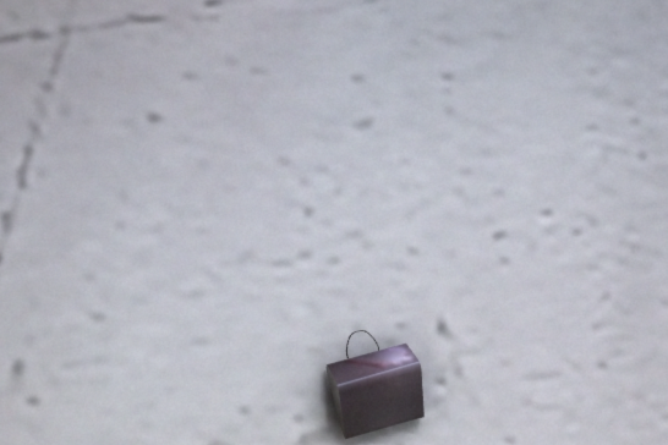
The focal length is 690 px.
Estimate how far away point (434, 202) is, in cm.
16.4
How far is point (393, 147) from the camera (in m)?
0.163
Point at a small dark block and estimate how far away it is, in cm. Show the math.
Location: (383, 396)
Opposite edges: (331, 389), (420, 367)
Span in pixels = √((420 - 331)² + (389 - 367)²) = 92 px
Actual span ≈ 2.0 cm
Depth = focal length × actual span / span in pixels = 690 × 2.0 / 92 = 15.0 cm
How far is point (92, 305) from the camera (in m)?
0.156
